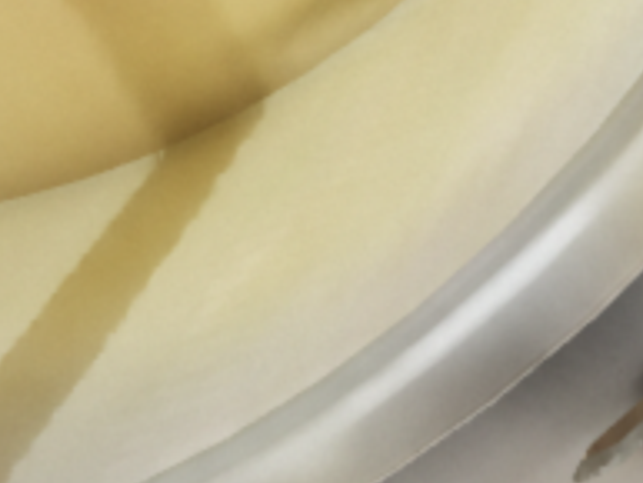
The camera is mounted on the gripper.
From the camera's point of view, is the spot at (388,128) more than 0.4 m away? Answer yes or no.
no
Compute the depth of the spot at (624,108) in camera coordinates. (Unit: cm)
15.3 cm
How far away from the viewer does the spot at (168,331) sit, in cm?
20.7 cm
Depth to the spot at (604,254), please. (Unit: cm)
15.7 cm
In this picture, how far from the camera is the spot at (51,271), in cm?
23.7 cm
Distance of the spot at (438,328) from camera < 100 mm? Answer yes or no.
no
